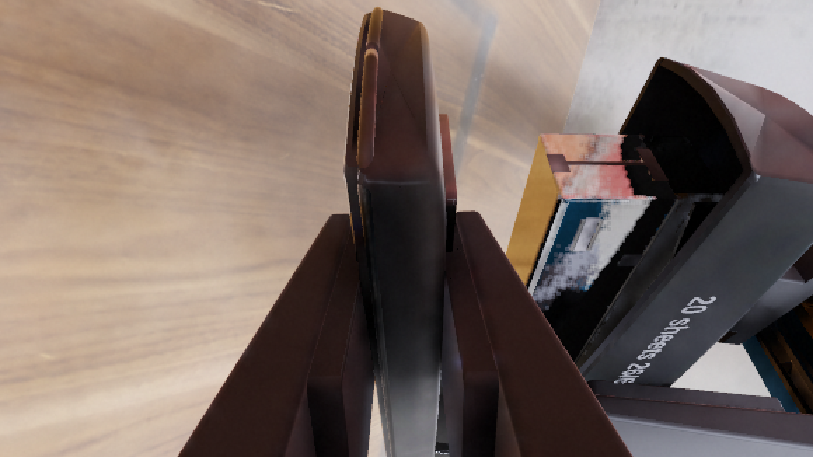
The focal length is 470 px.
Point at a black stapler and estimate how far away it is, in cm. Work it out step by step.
Pixel: (637, 234)
Opposite edges: (584, 133), (755, 303)
Apparent size = sqrt((755 - 584)^2 + (303 - 133)^2) = 241 px
True size ≈ 3.5 cm
Depth = focal length * true size / apparent size = 470 * 3.5 / 241 = 6.8 cm
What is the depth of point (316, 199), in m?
0.28
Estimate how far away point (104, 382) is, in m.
0.21
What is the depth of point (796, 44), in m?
0.44
